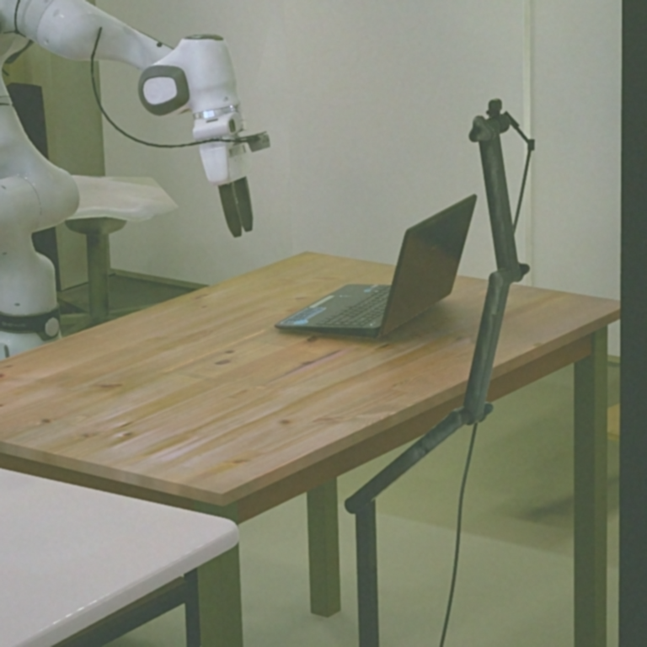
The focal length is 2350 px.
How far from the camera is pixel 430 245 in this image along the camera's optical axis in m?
4.056

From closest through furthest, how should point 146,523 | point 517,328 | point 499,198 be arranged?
point 146,523, point 499,198, point 517,328

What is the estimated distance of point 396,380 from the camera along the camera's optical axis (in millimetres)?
3820

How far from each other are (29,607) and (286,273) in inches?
66.43

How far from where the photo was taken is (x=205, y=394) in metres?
3.777

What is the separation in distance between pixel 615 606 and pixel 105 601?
2.057 m

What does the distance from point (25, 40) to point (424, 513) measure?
158.3 cm

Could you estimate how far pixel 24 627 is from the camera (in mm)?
2837

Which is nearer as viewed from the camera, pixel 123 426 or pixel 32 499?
pixel 32 499

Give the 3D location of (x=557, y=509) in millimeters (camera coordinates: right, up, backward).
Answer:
(528, -420, -5315)

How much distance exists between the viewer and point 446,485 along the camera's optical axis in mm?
5486

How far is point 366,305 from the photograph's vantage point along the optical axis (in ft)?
13.691

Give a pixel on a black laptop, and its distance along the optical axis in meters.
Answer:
(355, 314), 4.114 meters

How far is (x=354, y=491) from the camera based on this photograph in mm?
5466

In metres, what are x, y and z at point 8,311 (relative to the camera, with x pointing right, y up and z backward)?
(-0.581, 0.023, -4.331)

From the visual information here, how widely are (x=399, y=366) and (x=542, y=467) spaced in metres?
1.764

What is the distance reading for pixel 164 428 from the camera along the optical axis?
3.619m

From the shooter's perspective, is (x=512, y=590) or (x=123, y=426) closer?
(x=123, y=426)
